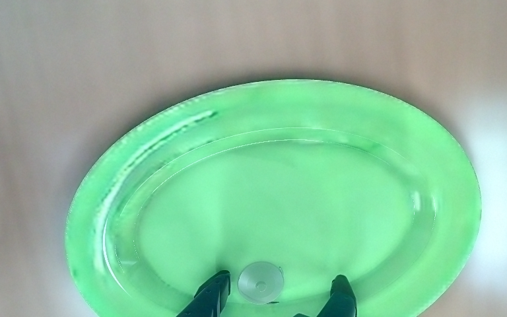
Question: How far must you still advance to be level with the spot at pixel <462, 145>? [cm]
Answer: 1.3 centimeters from the fingertips.

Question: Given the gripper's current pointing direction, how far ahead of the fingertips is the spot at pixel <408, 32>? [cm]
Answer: The spot at pixel <408, 32> is 1.1 centimeters ahead.

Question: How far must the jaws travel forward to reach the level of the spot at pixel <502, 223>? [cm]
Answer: Still 1.4 centimeters.

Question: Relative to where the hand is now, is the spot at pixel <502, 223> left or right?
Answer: I'd say right.

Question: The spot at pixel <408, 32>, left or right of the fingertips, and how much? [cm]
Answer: 8.3 centimeters right to line up with the spot at pixel <408, 32>.

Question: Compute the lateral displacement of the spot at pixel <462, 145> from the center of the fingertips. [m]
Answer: That's 0.120 meters right.

